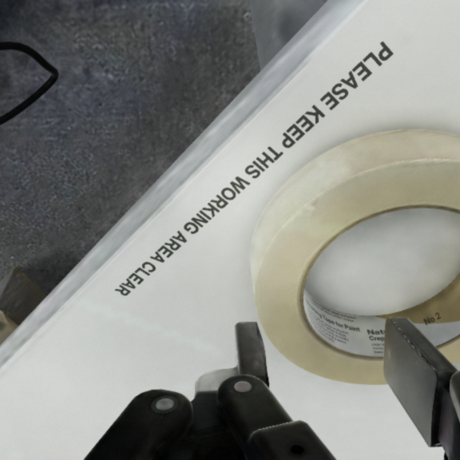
- Determine the left-right offset of the beige masking tape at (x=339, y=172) from the fingertips.
- Right by 1.0 cm.
- What is the lateral distance, with direction, from the gripper tips to point (x=199, y=196)?
A. right by 3.9 cm
B. left by 3.9 cm
- B
- Looking at the fingertips, which is closer: point (x=174, y=283) or point (x=442, y=27)?
A. point (x=442, y=27)
B. point (x=174, y=283)
- B
- Given the gripper's current pointing direction, how far ahead of the fingertips is the beige masking tape?
A. 5.0 cm
B. 2.3 cm
- B
- Give the along-axis distance from the fingertip plane to point (x=199, y=196).
A. 4.9 cm
B. 8.7 cm
C. 15.4 cm
D. 2.8 cm
- A
